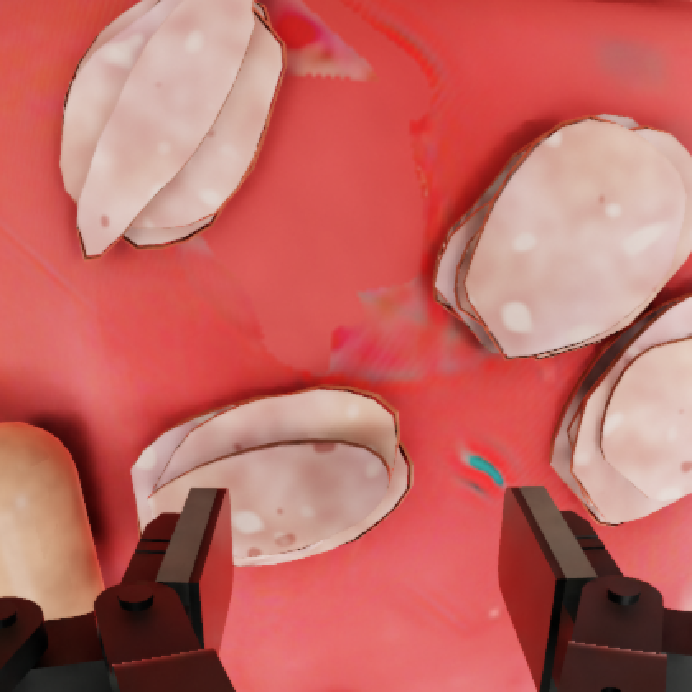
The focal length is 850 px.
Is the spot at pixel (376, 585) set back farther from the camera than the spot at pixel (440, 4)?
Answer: yes
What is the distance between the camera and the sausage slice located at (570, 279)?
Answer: about 183 millimetres
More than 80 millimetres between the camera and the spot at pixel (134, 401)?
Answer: yes
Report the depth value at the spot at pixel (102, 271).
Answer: about 192 millimetres
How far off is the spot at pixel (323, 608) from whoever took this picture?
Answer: about 215 millimetres
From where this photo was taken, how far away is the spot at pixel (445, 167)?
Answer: about 188 millimetres
